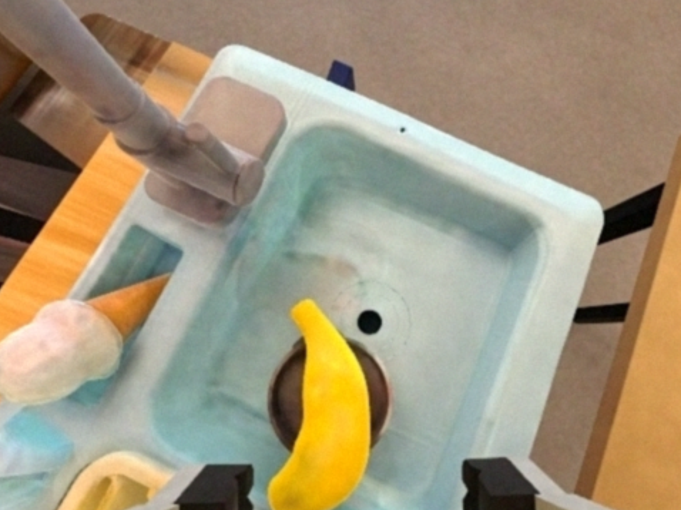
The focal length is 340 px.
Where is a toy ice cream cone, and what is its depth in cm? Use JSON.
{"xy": [37, 361], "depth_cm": 14.1}
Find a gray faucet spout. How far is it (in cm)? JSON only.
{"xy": [9, 6], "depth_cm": 8.6}
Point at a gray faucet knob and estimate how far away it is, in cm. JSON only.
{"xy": [250, 181], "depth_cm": 15.7}
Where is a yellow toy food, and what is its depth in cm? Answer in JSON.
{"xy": [324, 448], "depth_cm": 14.4}
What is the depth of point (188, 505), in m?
0.061
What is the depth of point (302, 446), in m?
0.147
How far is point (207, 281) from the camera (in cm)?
19.1
